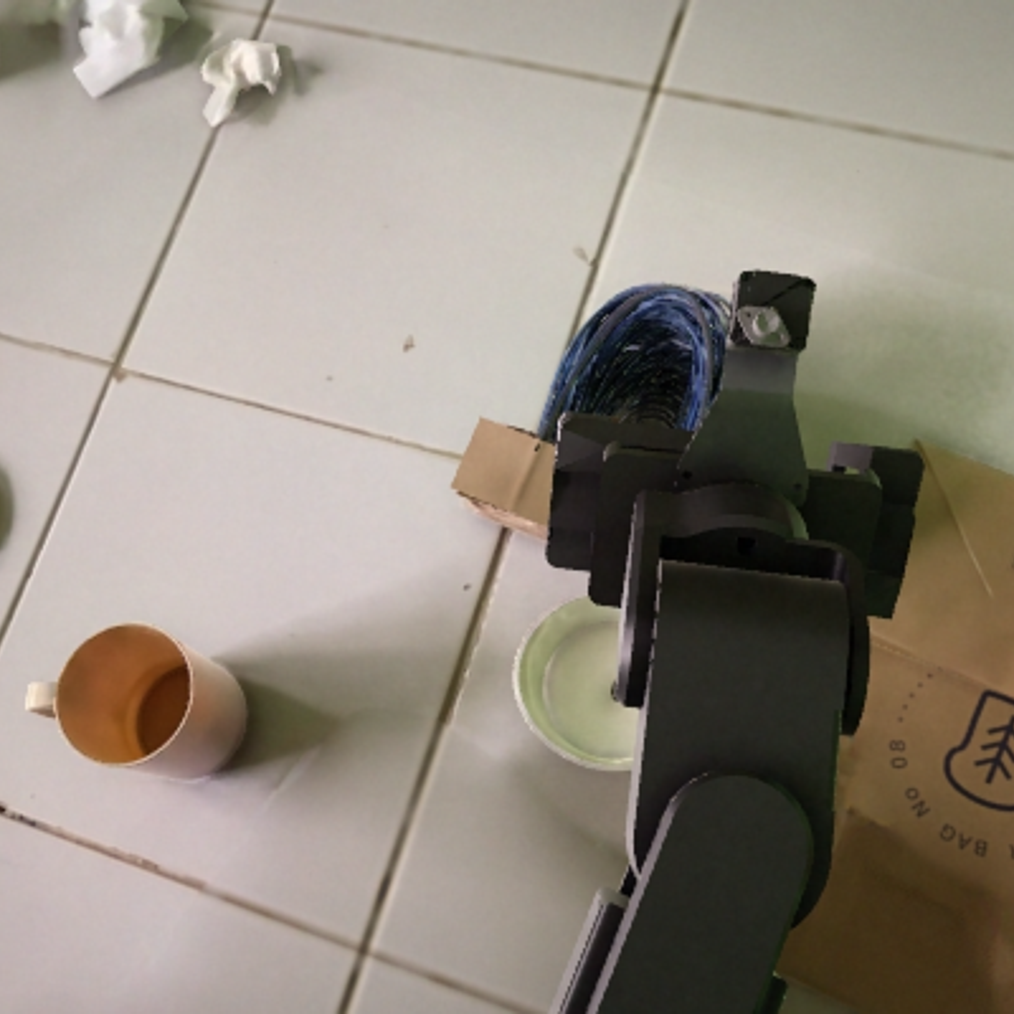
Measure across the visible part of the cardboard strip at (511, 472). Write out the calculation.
Real span ≈ 4.5 cm
Opposite edges: (498, 506), (527, 434)
Span in pixels = √((527 − 498)² + (506 − 434)²) = 78 px
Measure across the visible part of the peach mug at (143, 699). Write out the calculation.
Real span ≈ 8.2 cm
Opposite edges: (101, 765), (182, 641)
Span in pixels = √((182 − 101)² + (765 − 641)²) = 148 px
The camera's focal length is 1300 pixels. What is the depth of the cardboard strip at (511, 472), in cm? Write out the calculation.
Distance from the camera = focal length × real span ÷ span in pixels = 1300 × 4.5 ÷ 78 = 75.0 cm
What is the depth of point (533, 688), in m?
0.78
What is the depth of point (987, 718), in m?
0.74
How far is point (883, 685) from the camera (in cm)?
75.9
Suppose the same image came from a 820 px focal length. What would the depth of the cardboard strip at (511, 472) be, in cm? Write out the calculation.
Distance from the camera = focal length × real span ÷ span in pixels = 820 × 4.5 ÷ 78 = 47.3 cm
